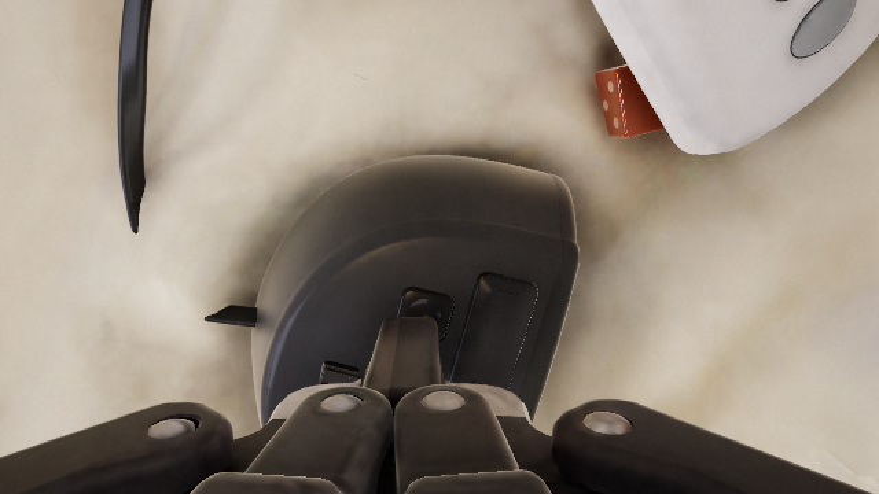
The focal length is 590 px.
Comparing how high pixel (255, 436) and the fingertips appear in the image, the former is lower.
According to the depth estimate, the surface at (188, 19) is 0.136 m from the camera.
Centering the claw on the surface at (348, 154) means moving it 0.016 m to the left and 0.041 m up.
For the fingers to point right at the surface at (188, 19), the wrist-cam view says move up.
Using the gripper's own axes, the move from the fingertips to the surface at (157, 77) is 0.060 m to the left, 0.058 m up and 0.031 m forward.
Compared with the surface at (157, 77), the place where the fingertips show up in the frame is lower.
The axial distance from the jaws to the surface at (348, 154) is 0.031 m.
